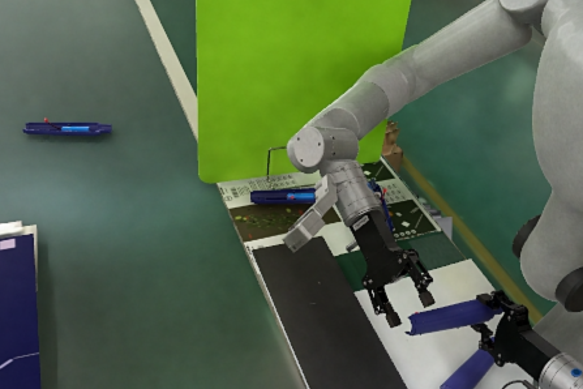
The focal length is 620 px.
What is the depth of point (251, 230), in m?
1.147
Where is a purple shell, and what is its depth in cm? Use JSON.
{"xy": [448, 313], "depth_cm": 84.4}
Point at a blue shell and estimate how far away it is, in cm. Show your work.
Location: (58, 131)
Edges: (26, 126), (111, 130)
Apparent span = sqrt((111 - 26)^2 + (130 - 126)^2) = 85 px
True span ≈ 17.4 cm
Distance from the camera = focal length * true span / apparent span = 620 * 17.4 / 85 = 126.9 cm
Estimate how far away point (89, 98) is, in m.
1.440
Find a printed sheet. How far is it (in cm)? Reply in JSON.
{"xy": [277, 223], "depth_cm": 117.3}
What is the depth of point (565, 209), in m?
0.972
